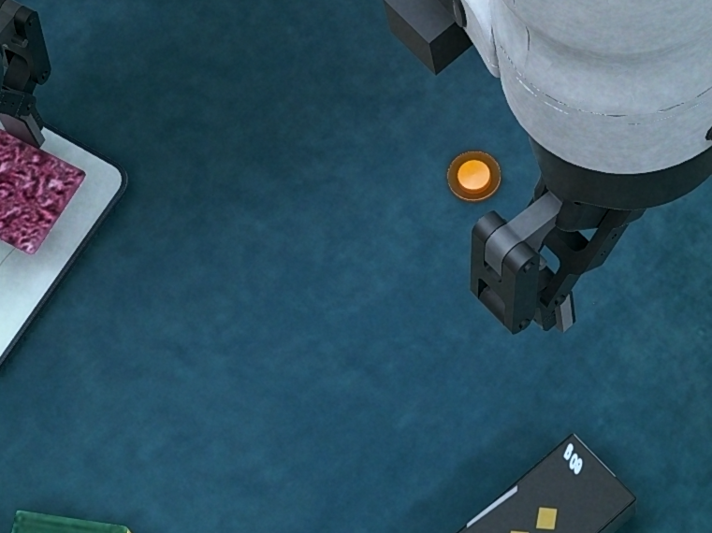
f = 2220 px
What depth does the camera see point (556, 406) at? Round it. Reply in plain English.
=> That's 4 ft.
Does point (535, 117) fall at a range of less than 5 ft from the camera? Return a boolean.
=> True
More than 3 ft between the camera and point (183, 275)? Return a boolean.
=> True
